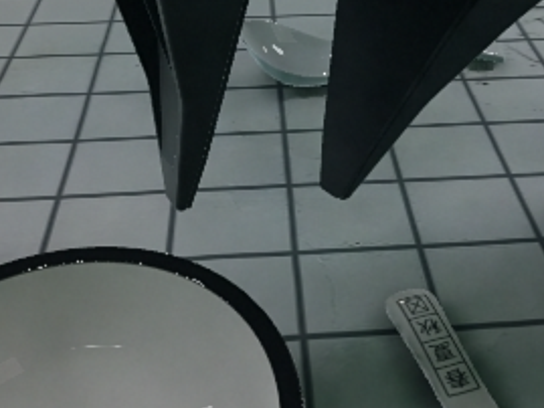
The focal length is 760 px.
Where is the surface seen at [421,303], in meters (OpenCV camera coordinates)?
(0.050, 0.033, 0.260)

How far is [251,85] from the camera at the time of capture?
15.06 inches

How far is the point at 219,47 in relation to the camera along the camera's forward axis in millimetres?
125

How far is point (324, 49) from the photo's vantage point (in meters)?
0.387

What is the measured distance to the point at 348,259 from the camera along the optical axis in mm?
289

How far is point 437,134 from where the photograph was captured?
34.7 centimetres

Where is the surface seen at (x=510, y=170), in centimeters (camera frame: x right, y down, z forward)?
(10.3, -1.5, 32.6)

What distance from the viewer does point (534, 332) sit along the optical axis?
260mm

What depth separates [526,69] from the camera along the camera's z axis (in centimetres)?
38.9

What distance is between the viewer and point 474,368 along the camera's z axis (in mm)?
241

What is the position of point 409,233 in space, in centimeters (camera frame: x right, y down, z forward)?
(5.4, 1.1, 29.8)

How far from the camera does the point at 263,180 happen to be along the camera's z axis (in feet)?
1.064

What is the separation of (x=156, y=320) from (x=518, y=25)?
0.982 feet
